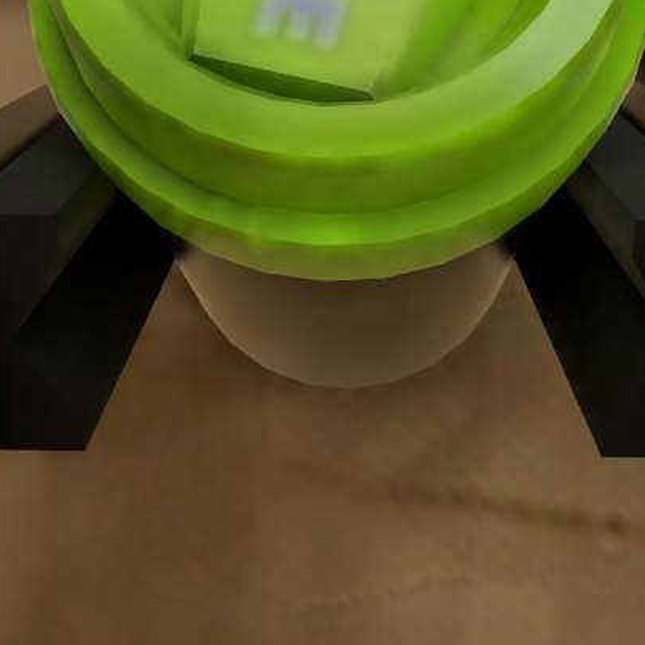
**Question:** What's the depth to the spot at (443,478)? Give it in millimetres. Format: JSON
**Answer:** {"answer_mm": 153}

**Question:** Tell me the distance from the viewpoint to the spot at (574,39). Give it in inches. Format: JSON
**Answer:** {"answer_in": 2.4}

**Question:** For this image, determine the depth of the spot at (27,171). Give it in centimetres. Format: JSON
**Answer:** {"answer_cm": 7.5}

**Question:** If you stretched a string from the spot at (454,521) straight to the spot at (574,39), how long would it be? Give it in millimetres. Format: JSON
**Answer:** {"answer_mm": 103}

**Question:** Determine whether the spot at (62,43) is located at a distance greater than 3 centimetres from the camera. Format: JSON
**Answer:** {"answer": true}

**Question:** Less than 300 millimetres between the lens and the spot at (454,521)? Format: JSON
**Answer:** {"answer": true}

